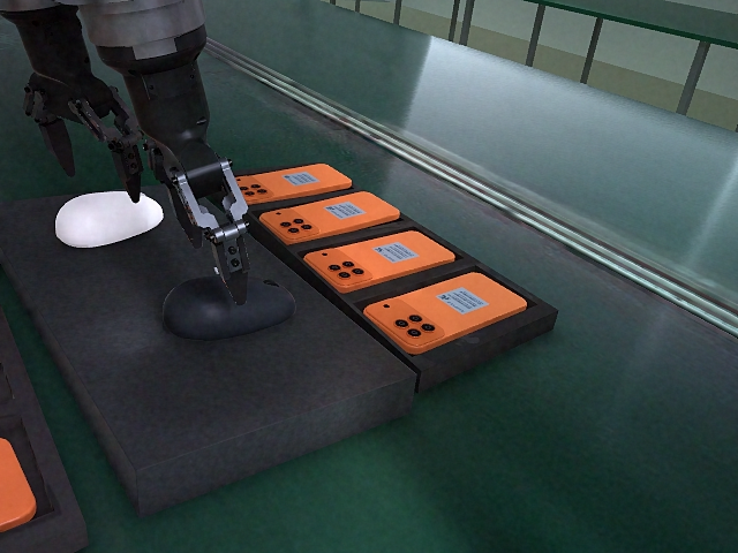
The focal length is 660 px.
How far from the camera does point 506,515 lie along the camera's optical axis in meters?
0.451

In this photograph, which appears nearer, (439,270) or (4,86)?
(439,270)

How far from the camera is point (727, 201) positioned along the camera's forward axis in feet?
3.545

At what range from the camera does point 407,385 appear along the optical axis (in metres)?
0.512

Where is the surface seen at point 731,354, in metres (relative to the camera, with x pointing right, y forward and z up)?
(0.366, 0.666, -0.079)

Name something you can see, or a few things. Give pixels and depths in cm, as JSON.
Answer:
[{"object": "black mouse", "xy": [194, 311], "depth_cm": 51.3}, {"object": "white mouse", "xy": [90, 220], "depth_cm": 64.3}, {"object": "phone", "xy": [348, 218], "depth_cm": 78.6}]

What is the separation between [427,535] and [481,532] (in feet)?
0.121

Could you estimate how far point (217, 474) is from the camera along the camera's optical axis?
436 mm

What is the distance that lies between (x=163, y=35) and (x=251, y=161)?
0.601m

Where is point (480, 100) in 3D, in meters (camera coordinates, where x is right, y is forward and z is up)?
(0.253, 1.501, 0.400)

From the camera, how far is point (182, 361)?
0.498m

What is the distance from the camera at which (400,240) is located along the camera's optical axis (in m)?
0.760

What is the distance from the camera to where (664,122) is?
59.66 inches

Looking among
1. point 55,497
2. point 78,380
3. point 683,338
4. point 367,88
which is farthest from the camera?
point 367,88

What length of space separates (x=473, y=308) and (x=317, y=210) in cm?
25.2

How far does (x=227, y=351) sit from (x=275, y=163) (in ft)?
1.768

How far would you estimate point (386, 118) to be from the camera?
50.72 inches

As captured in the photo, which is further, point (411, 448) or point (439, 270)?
point (439, 270)
